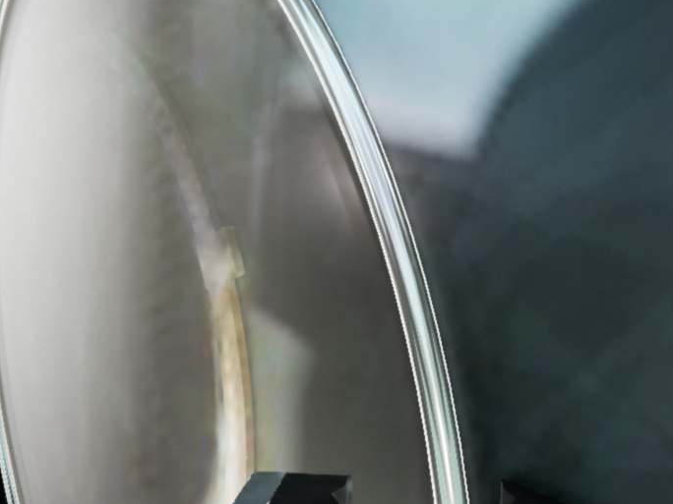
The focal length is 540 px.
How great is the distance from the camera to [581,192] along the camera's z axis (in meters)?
0.064

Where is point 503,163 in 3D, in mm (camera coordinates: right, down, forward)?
(24, -13, 73)

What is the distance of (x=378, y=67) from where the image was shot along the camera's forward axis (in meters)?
0.090

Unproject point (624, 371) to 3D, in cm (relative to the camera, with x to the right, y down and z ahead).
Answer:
(3.6, 1.5, 6.1)

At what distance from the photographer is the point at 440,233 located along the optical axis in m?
0.083

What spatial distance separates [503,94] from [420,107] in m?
0.016

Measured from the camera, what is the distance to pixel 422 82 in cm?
8.3

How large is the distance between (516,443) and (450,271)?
2.7cm

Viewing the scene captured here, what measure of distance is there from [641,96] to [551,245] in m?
0.022

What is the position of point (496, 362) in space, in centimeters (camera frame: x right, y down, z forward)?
(2.5, 1.6, 7.7)

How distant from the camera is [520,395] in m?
0.074

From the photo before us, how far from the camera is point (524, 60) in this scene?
0.225ft

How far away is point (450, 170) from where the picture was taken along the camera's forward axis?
0.264 feet

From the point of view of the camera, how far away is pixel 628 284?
6.0 centimetres

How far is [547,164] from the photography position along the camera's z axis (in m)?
0.067
